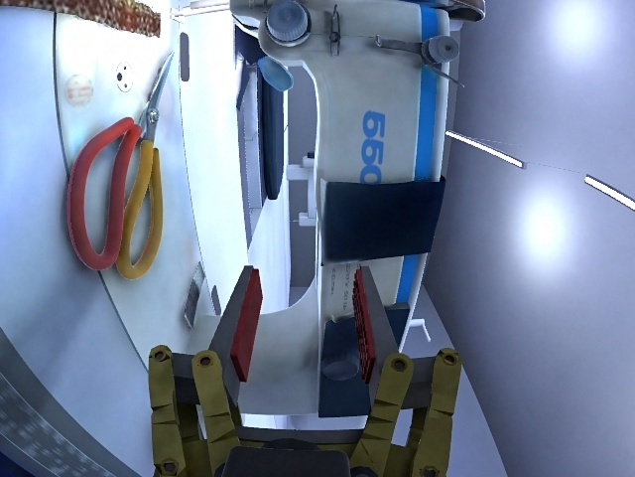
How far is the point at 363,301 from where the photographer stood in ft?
0.43

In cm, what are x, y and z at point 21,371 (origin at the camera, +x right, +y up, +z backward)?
(-13.4, -6.0, -7.5)

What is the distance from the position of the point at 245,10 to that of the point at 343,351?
0.26 m

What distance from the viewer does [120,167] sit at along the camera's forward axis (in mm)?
158

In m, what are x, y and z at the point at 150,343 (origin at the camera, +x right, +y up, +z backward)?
(-0.139, -0.087, -0.208)

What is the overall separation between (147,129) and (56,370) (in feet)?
0.58

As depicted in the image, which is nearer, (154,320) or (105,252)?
(105,252)

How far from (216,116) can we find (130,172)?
23.9 centimetres

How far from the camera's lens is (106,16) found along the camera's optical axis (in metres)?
0.11

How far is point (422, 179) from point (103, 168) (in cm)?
20.7

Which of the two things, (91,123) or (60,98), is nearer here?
(60,98)

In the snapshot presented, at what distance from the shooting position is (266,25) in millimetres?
119

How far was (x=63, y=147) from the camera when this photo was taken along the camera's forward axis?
111 millimetres

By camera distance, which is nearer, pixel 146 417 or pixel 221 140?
pixel 146 417

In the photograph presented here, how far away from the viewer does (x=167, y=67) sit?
0.20 meters

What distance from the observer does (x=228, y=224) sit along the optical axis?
482 mm

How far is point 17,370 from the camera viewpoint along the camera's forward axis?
7.3cm
